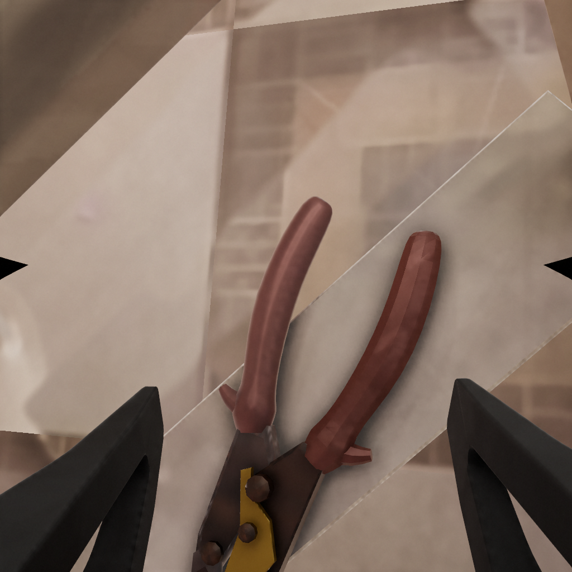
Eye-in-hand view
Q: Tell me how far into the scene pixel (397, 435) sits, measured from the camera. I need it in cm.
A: 26.0 cm from the camera.
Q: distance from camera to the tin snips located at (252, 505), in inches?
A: About 10.0 in.
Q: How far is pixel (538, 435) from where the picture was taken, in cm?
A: Maybe 9.7 cm.
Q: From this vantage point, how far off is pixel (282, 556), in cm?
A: Approximately 25.1 cm.
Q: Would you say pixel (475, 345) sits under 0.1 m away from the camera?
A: no
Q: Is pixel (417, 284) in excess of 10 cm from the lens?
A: yes
